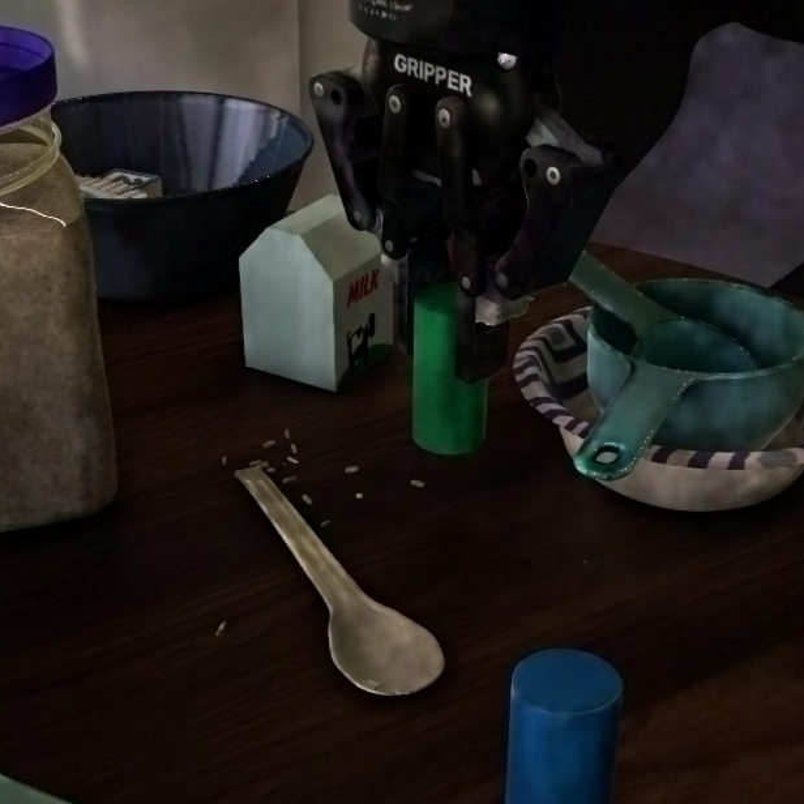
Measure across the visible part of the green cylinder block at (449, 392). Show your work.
Actual span ≈ 6.5 cm
Edge pixels: (449, 454), (451, 283)
Apparent span = √((451 − 449)² + (454 − 283)²) = 171 px
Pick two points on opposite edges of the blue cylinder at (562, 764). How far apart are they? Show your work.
Actual span ≈ 2.9 cm
Edge pixels: (507, 761), (614, 767)
Apparent span = √((614 − 507)² + (767 − 761)²) = 107 px
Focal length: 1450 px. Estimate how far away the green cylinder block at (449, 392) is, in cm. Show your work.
Depth = focal length × actual span / apparent span = 1450 × 6.5 / 171 = 55.1 cm
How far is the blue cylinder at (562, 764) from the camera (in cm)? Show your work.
Depth = focal length × actual span / apparent span = 1450 × 2.9 / 107 = 39.3 cm
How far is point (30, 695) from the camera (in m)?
0.474
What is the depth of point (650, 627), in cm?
50.9
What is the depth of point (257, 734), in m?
0.459
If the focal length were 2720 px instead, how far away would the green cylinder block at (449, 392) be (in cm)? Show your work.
Depth = focal length × actual span / apparent span = 2720 × 6.5 / 171 = 103.4 cm
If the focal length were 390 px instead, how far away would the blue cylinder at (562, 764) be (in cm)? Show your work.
Depth = focal length × actual span / apparent span = 390 × 2.9 / 107 = 10.6 cm
